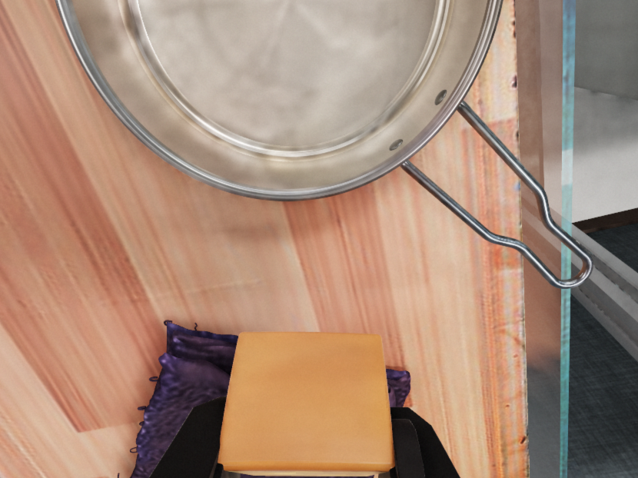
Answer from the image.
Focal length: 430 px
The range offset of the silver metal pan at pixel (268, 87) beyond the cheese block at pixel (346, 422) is thirty-five millimetres.
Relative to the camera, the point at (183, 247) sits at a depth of one hundred fifty-five millimetres.
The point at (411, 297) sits one hundred sixty-five millimetres from the camera.
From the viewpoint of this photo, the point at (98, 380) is one hundred eighty-two millimetres away.
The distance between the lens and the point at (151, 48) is one hundred twenty-five millimetres.
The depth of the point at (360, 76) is one hundred twenty-nine millimetres.
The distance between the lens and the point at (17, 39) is one hundred twenty-five millimetres.
